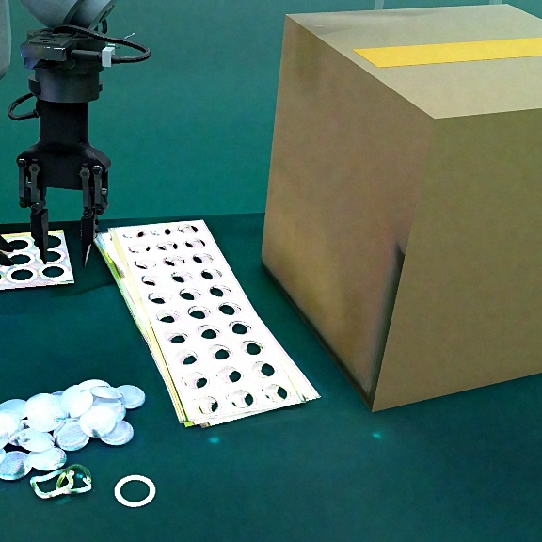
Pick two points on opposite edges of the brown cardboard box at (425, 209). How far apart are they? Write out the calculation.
Physical span ~ 40.2 cm
Edges: (425, 7), (425, 399)
Apparent span = 399 - 7 = 392 px
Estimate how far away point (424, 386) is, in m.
0.792
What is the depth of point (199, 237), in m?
1.024
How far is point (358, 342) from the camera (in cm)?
78.8
